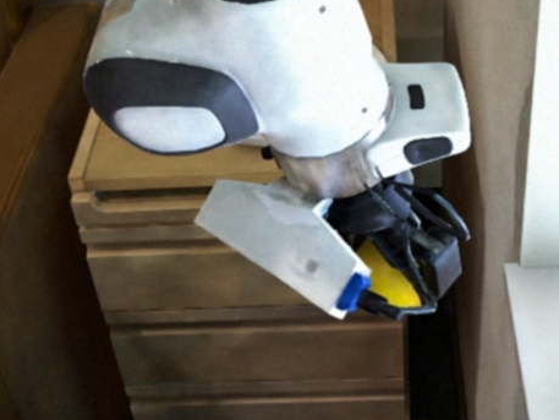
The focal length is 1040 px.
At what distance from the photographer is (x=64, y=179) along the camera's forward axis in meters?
1.470

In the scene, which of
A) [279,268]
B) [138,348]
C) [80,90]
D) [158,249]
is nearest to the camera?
[279,268]

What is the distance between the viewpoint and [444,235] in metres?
0.727

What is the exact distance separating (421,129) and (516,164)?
0.342 metres

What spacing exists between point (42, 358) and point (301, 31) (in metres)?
0.893

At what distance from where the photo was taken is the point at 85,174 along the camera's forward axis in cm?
123.3

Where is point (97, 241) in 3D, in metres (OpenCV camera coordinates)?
(-0.220, 0.039, 1.259)

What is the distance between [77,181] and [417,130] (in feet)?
2.165

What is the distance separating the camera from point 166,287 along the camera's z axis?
4.269ft

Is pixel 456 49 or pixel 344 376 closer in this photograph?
pixel 344 376

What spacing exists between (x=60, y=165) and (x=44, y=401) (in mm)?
327

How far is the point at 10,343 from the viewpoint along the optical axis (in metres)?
1.241

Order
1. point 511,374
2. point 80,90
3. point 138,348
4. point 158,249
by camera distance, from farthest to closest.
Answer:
point 80,90, point 138,348, point 158,249, point 511,374

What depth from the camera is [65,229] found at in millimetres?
1467

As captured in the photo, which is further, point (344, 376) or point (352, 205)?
point (344, 376)

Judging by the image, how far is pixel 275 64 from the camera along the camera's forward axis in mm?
582

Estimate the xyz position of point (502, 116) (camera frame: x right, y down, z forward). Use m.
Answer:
(0.229, -0.096, 1.069)

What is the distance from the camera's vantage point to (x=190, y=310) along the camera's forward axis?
1327 millimetres

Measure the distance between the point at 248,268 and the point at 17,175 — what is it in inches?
12.36

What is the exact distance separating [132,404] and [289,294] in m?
0.317

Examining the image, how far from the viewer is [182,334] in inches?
53.39

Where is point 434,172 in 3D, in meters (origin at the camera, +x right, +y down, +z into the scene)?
(0.315, -0.077, 2.103)

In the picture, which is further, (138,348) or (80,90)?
(80,90)
